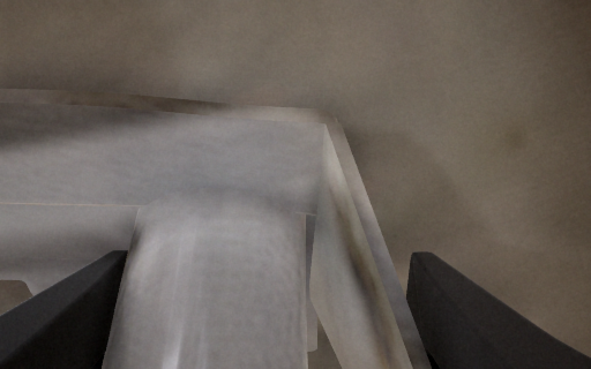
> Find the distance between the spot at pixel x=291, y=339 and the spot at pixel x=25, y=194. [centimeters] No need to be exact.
4 cm.
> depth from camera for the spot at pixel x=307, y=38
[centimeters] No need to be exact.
10 cm.
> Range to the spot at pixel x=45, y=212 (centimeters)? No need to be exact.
9 cm.
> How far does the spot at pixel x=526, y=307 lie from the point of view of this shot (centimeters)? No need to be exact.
13 cm.
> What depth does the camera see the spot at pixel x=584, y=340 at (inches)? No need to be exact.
5 in.
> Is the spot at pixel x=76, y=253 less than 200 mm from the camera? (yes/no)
Yes.
